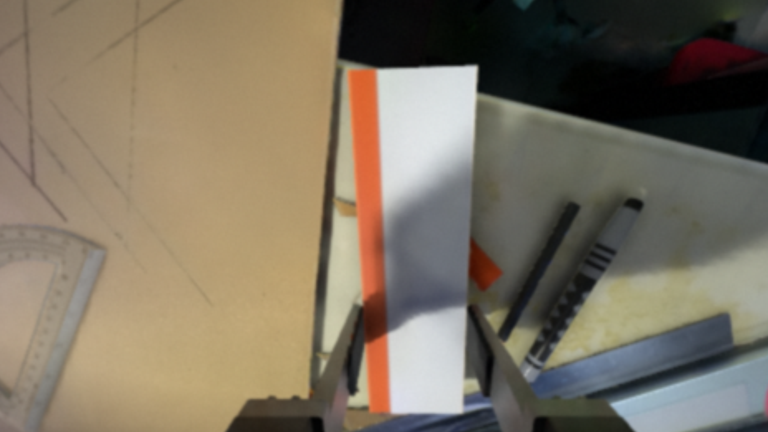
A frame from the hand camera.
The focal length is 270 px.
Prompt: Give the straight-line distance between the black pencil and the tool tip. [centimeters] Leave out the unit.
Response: 9.4

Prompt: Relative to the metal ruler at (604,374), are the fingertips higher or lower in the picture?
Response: higher

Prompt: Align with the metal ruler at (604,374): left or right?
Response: right

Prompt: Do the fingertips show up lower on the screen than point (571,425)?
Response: no

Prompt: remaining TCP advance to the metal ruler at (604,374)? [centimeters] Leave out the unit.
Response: 1.4

